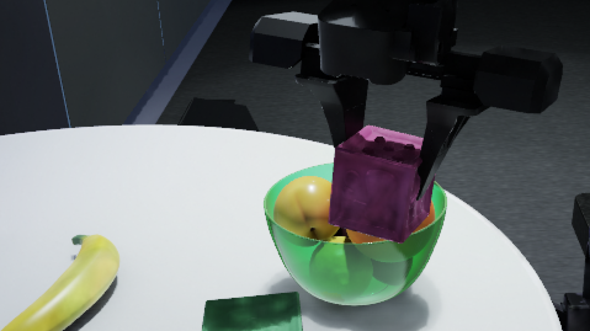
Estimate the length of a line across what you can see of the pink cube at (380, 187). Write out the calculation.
Real size ≈ 7.4 cm
Edges: (369, 234), (394, 131)
Apparent size = √((394 - 369)² + (234 - 131)²) = 106 px
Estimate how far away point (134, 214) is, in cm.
86.1
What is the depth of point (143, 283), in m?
0.741
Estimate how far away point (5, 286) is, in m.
0.745
